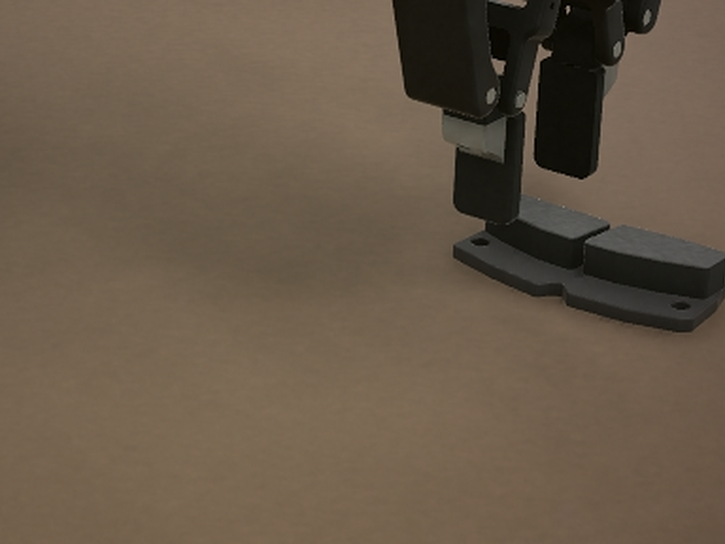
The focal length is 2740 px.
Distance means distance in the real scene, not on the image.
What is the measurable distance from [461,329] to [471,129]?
0.062 metres

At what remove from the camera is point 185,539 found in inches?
28.62

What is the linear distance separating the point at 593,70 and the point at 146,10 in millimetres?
283

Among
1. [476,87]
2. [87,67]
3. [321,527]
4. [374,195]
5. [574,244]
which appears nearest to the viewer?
[321,527]

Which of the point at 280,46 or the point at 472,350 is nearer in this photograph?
the point at 472,350

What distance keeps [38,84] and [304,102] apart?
4.00 inches

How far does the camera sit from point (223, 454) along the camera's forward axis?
2.529 ft

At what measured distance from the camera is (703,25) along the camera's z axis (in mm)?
1118

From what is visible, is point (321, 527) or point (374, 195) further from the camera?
point (374, 195)

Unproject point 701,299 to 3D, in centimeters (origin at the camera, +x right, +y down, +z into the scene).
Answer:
(10.7, 0.9, 86.4)

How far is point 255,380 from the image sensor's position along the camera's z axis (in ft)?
2.668

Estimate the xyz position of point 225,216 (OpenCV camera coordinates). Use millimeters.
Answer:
(-46, -19, 925)

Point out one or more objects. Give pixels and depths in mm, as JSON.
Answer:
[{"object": "dark grey curved block", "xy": [569, 267], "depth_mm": 881}]

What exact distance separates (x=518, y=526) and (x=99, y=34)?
41.0cm

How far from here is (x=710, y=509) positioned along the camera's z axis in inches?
29.57

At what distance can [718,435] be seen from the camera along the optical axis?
2.595 ft

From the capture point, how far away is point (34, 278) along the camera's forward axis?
874mm

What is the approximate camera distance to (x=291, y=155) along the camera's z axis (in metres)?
0.976
